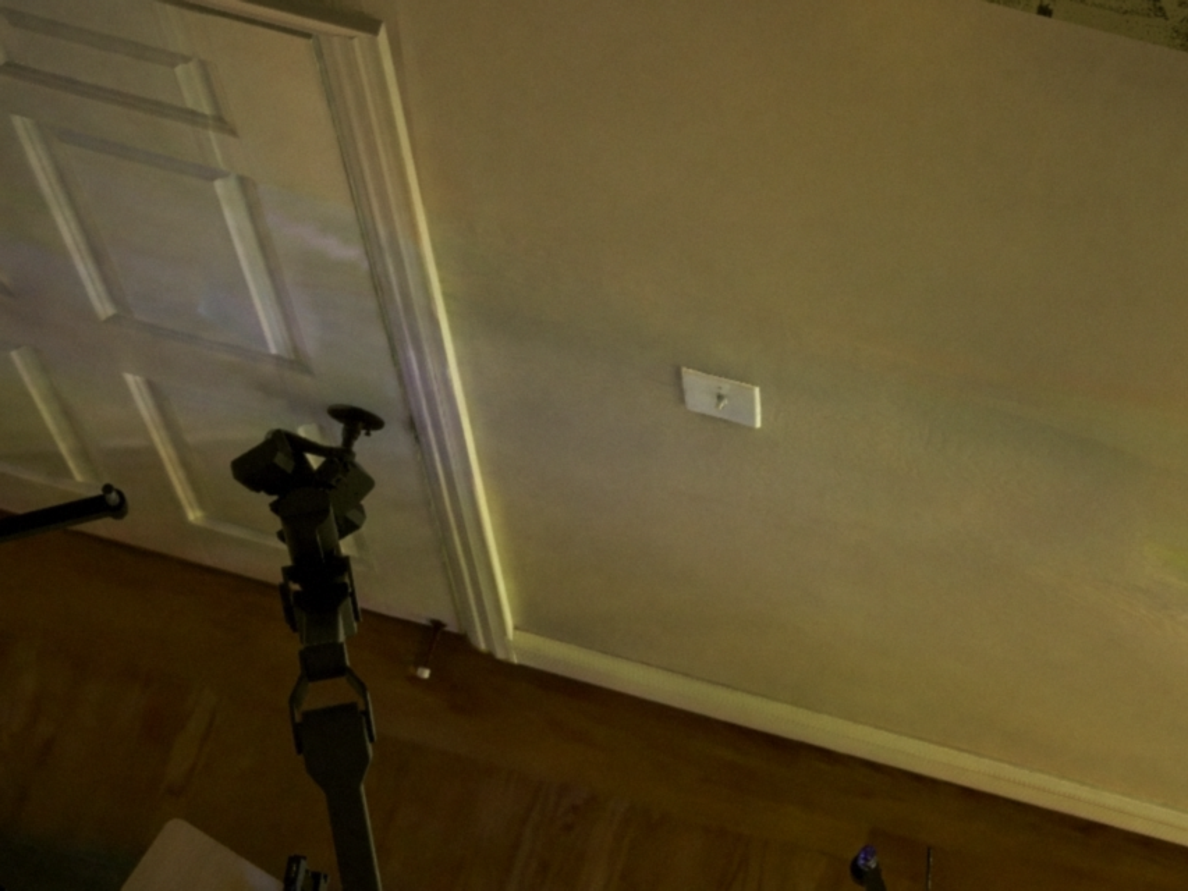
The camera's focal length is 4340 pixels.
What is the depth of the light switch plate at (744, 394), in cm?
445.0
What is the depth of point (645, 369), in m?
4.440
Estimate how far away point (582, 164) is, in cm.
393.0
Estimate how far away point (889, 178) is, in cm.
375.4
